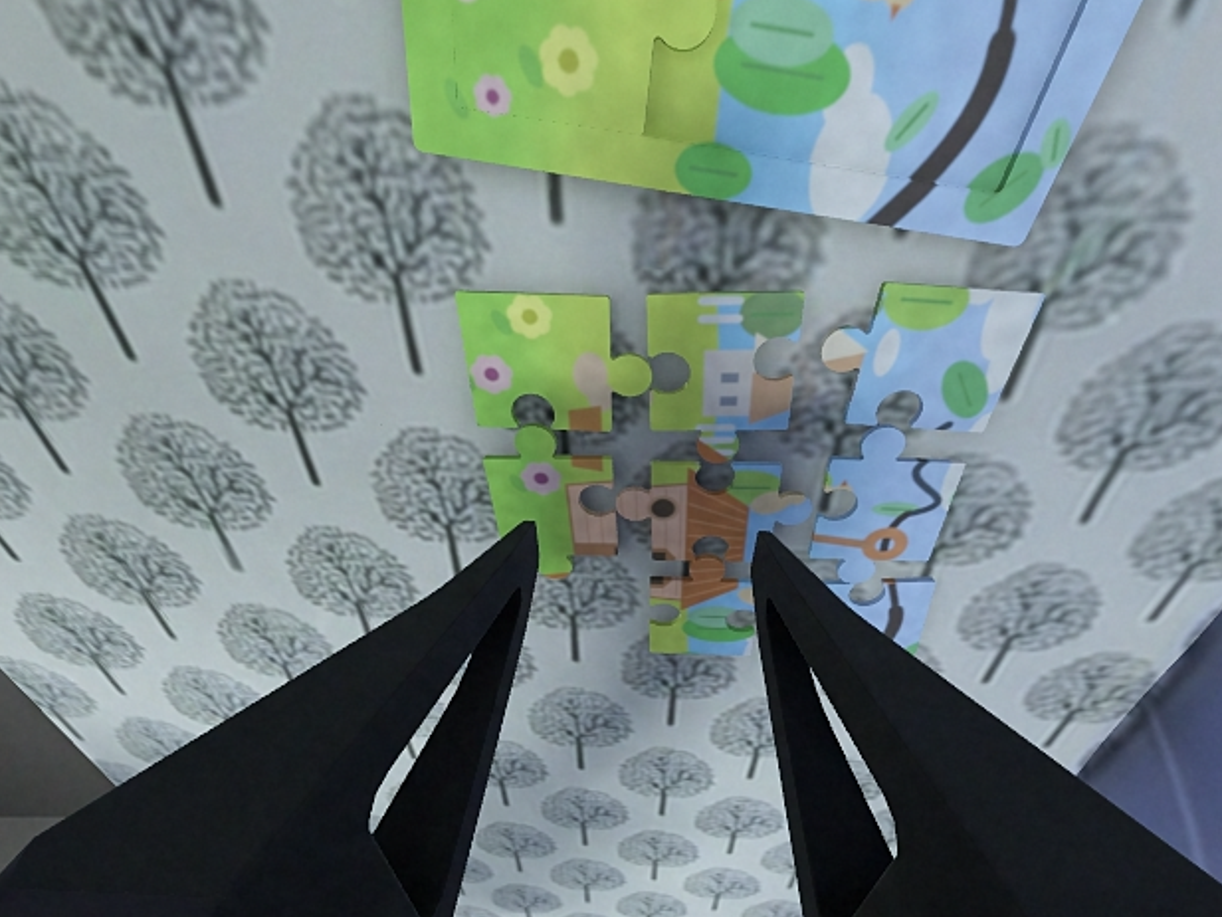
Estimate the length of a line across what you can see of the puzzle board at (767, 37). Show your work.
Real span ~ 14.8 cm
Edges: (404, 37), (1124, 37)
Span in pixels = 1124 - 404 = 720 px
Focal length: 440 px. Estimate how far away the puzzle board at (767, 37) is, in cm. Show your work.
Distance = focal length * real span / span in pixels = 440 * 14.8 / 720 = 9.0 cm
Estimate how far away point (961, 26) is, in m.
0.091
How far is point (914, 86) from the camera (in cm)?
9.6
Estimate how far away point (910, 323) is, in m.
0.119
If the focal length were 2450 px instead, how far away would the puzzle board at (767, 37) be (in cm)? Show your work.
Distance = focal length * real span / span in pixels = 2450 * 14.8 / 720 = 50.4 cm
